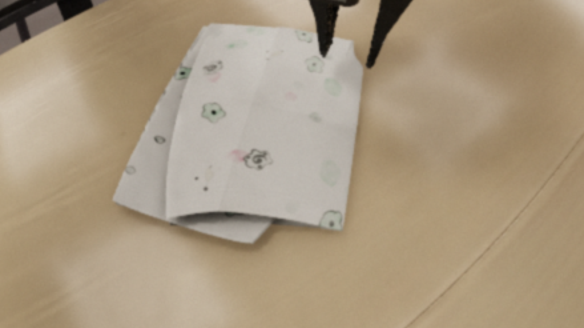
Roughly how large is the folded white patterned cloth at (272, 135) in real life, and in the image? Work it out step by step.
Real span ≈ 14.7 cm
Opposite edges: (149, 118), (353, 147)
Span in the image = √((353 − 149)² + (147 − 118)²) = 206 px
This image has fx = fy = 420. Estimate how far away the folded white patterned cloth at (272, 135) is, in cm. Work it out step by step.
Distance = focal length × real span / span in the image = 420 × 14.7 / 206 = 30.0 cm
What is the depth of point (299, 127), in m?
0.28
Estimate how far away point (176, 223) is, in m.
0.24
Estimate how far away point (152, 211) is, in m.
0.25
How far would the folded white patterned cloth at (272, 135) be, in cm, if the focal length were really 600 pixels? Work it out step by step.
Distance = focal length × real span / span in the image = 600 × 14.7 / 206 = 42.8 cm
